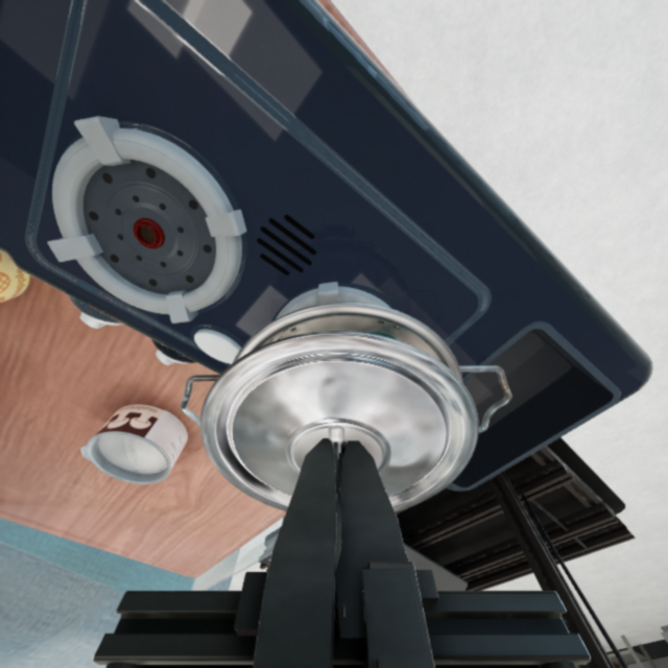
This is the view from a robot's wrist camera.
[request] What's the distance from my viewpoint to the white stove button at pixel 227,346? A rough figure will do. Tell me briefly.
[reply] 16 centimeters from the camera.
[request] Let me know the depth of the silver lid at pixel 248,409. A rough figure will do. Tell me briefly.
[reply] The silver lid at pixel 248,409 sits about 10 centimeters away.
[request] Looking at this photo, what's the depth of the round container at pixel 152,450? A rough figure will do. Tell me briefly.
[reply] Around 24 centimeters.
